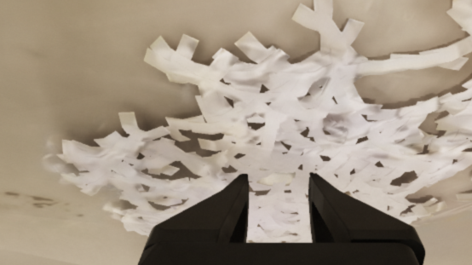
In this picture, the spot at x=389, y=181 is left of the gripper or right?

Right.

do i go right to grab the spot at x=254, y=237?

No.

In the wrist cam, what up/down offset separates the end effector's pointing axis from the spot at x=254, y=237? Answer in metres.

Down 0.049 meters.

How far forward until the jaws are level with the spot at x=254, y=237? Answer in metres.

0.018 meters.

